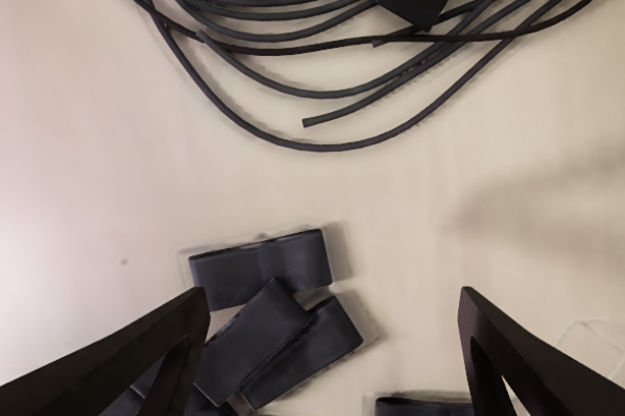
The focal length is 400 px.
- wrist-cam end effector alignment to the black cords near (x=568, y=14): 92 mm right, 79 mm up
- gripper translation to pixel (x=401, y=179): 26 mm right, 14 mm up, 60 mm forward
- remaining gripper advance to the black cords near (x=568, y=14): 78 mm
- lateral correction for pixel (x=436, y=136): right
- pixel (x=436, y=136) forward separation from the gripper tips along the gripper's axis: 67 mm
